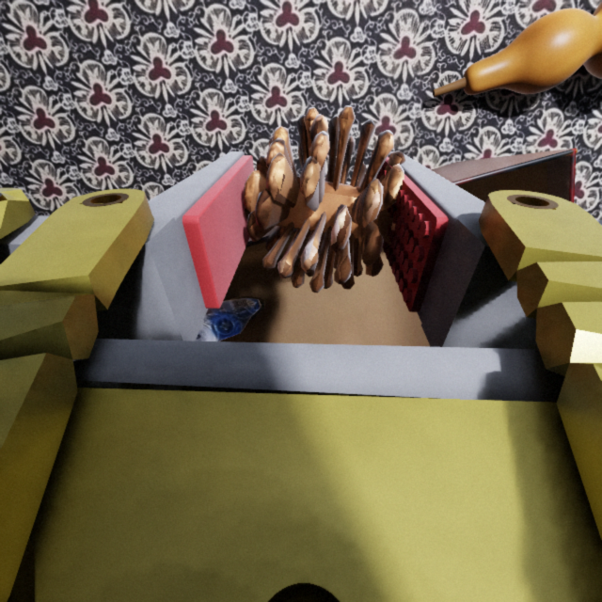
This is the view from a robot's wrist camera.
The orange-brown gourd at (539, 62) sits 198 millimetres from the gripper's fingertips.
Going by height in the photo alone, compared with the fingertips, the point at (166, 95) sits higher.
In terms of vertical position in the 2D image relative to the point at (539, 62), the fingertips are further down.
